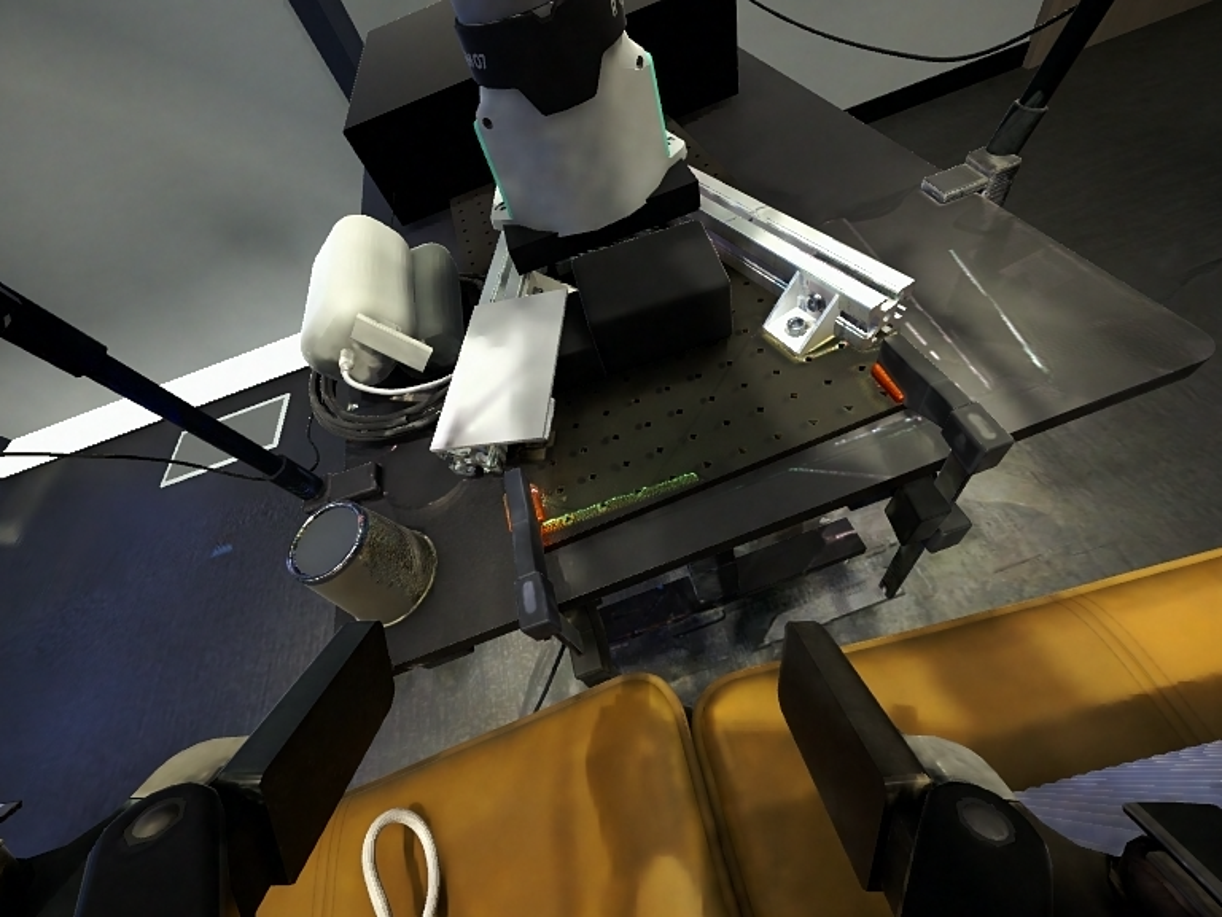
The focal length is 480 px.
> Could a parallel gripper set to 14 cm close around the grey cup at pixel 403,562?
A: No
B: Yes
B: Yes
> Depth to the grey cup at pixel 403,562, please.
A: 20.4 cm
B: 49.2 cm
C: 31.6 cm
C: 31.6 cm
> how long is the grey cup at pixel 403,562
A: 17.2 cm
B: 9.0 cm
B: 9.0 cm
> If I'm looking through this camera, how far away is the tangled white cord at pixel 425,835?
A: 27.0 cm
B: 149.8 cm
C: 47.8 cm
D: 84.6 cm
A: 27.0 cm
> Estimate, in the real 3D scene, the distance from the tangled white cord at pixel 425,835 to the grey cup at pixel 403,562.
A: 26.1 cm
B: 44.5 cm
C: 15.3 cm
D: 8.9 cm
C: 15.3 cm
